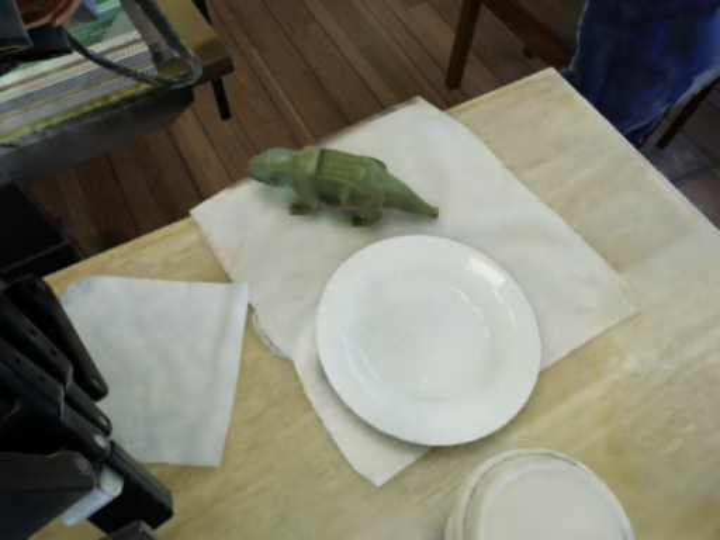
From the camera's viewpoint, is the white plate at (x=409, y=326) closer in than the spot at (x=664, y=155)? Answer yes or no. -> yes
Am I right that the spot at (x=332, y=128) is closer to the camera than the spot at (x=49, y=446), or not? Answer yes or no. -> no
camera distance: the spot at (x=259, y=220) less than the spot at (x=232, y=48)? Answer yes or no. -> yes
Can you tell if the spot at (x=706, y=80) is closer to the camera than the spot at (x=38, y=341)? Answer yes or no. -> no
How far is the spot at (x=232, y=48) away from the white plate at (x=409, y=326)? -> 1750 mm
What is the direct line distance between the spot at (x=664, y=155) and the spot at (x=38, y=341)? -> 1925 mm
